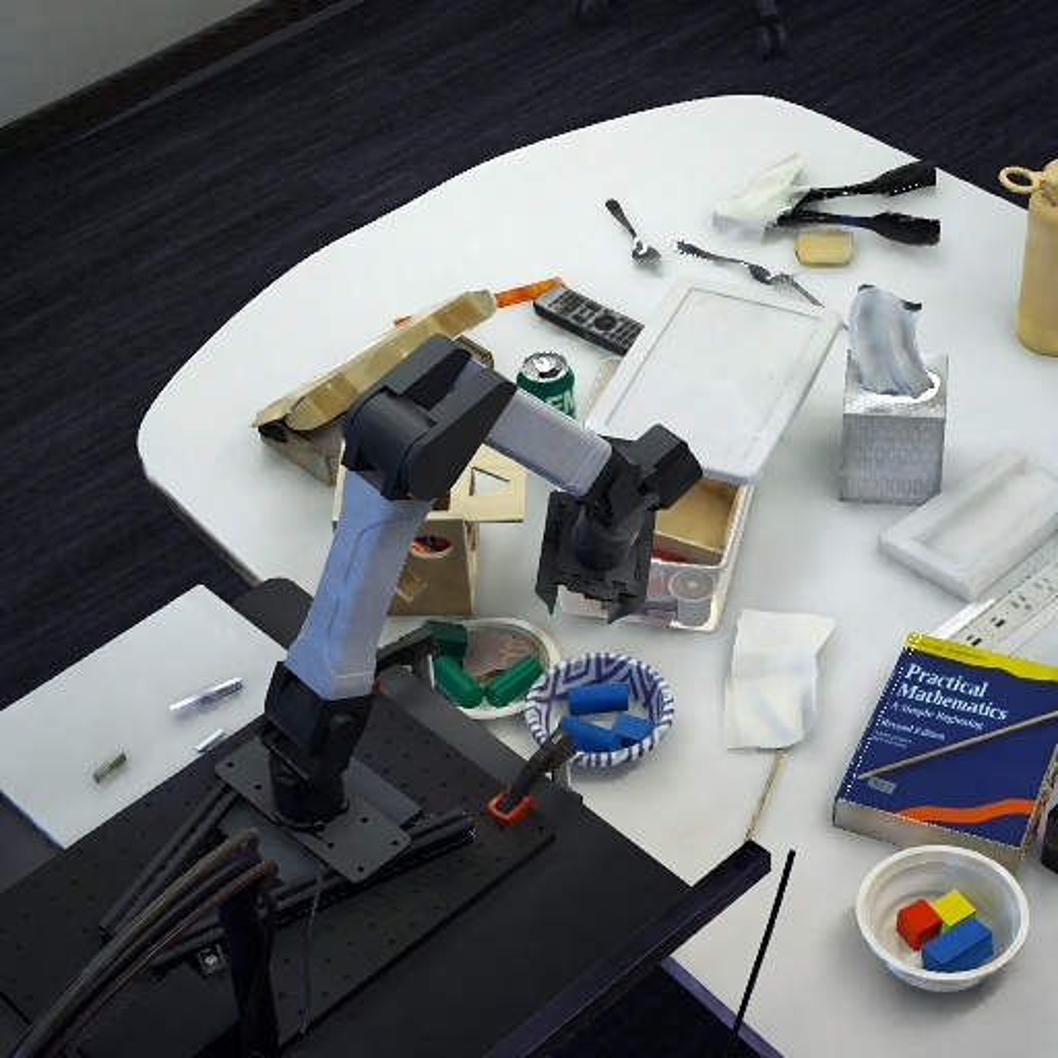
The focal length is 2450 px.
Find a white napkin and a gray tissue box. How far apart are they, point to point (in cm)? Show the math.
White napkin: pixel (759, 685), depth ~ 250.9 cm
Gray tissue box: pixel (875, 439), depth ~ 265.7 cm
Gap in the image plane ~ 29.2 cm
Depth gap = 265.7 - 250.9 = 14.8 cm
Straight-line distance = sqrt(gap in the image plane**2 + depth gap**2) = sqrt(29.2**2 + 14.8**2) = 32.7 cm
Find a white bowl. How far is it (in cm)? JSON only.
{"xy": [972, 877], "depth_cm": 227.4}
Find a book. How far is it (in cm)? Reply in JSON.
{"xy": [937, 802], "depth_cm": 233.9}
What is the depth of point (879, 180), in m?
3.14
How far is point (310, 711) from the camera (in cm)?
208.7
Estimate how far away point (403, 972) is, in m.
2.10
